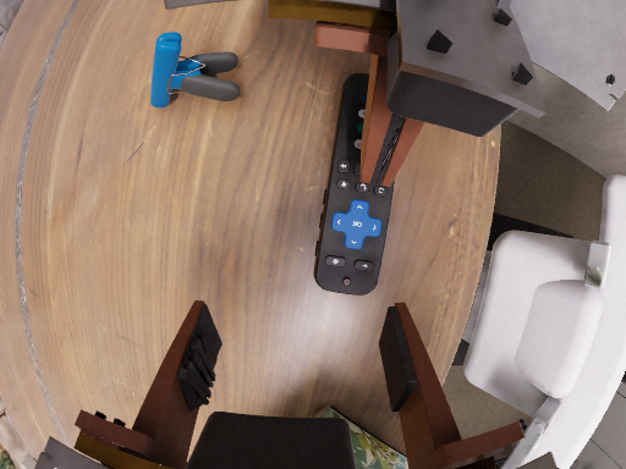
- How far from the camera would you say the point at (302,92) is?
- 17.0 centimeters
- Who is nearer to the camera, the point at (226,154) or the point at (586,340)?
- the point at (226,154)
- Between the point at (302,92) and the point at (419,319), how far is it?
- 18.1 centimeters
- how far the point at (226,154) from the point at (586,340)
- 48.8 centimeters
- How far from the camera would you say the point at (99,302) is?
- 18.9 centimeters
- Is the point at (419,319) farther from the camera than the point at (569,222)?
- no
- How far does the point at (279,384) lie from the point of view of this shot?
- 19.0 centimeters
